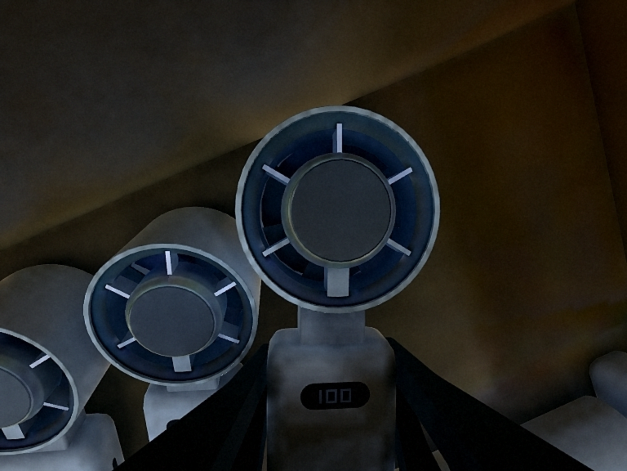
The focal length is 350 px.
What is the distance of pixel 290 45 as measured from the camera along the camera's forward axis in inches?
2.66

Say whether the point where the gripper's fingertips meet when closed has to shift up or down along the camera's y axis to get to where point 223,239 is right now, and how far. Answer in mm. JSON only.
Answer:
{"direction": "up", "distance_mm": 43}

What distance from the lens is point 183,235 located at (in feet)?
0.38

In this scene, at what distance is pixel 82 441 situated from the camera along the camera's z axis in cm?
14.6

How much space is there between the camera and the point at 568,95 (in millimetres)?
166

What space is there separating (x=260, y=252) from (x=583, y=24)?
7.09 inches

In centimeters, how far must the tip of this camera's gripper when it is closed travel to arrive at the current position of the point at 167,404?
6.8

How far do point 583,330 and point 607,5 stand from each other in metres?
0.16

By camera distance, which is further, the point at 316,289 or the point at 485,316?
the point at 485,316

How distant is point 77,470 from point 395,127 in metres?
0.18

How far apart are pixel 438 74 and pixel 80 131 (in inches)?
5.82

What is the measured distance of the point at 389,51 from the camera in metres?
0.10

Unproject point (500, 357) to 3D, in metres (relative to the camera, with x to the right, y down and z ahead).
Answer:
(0.104, 0.068, 0.195)

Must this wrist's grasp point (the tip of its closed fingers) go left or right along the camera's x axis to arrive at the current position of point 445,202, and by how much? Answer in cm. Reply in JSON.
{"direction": "right", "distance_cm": 6.0}

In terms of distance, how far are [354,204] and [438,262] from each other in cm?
10.2

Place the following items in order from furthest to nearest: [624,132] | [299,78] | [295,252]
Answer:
1. [624,132]
2. [295,252]
3. [299,78]

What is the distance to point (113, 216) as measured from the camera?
158 millimetres

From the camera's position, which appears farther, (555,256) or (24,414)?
(555,256)

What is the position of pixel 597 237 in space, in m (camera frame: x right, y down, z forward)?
(0.150, 0.001, 0.184)

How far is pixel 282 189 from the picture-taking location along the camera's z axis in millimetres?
109

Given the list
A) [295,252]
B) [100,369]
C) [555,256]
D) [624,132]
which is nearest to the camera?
[295,252]

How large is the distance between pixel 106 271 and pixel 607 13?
0.22 metres

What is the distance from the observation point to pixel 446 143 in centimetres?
16.6

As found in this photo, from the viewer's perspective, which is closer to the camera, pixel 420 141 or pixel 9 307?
pixel 9 307

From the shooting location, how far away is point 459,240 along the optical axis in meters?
0.18

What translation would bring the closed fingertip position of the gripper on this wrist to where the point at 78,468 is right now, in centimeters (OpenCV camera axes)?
(-10.1, 5.0, 0.9)

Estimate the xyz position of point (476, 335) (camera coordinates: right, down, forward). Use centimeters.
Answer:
(8.9, 5.4, 19.0)
